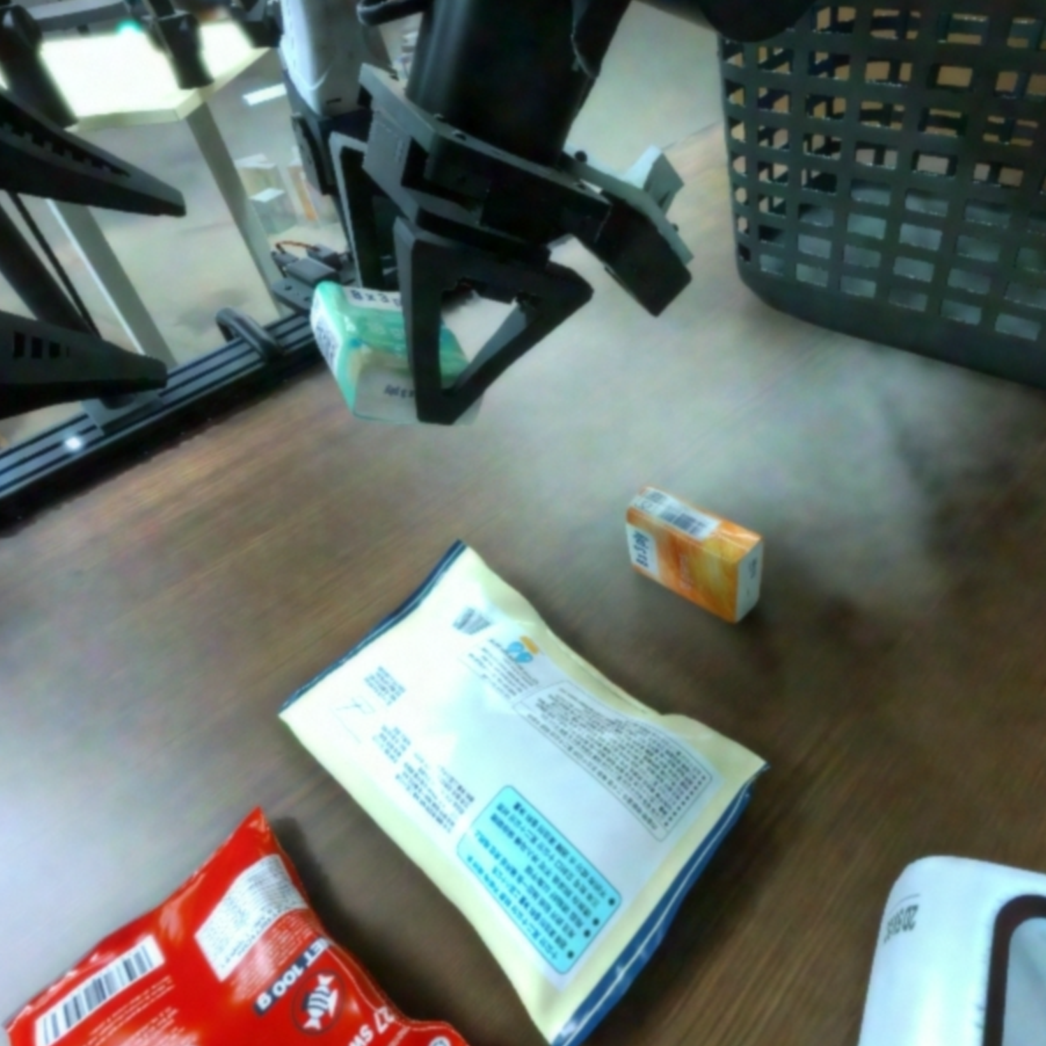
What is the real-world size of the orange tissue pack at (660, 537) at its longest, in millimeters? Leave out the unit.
78
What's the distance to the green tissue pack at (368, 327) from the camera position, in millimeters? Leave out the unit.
279
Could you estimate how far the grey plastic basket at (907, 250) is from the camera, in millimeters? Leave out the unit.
464
